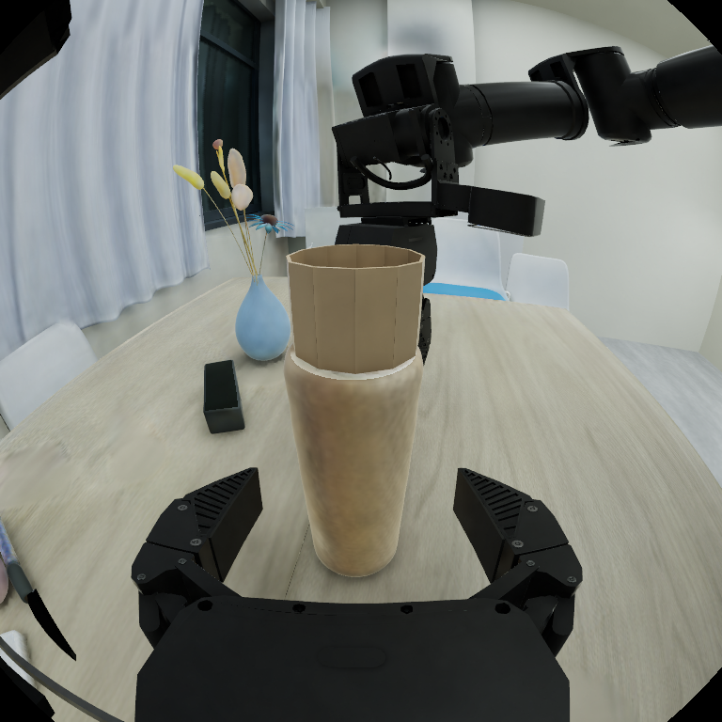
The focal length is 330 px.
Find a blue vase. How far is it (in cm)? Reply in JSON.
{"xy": [264, 320], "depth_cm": 43.6}
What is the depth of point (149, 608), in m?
0.07
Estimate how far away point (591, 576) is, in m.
0.17
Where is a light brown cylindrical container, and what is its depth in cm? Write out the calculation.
Position in the image: (357, 516)
Opposite edges: (289, 410), (417, 411)
Apparent size = sqrt((417 - 289)^2 + (411 - 410)^2) = 128 px
Actual size: about 5.7 cm
Distance = focal length * actual size / apparent size = 330 * 5.7 / 128 = 14.7 cm
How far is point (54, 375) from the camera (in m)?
0.61
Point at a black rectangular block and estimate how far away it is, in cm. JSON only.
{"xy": [220, 414], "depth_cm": 32.4}
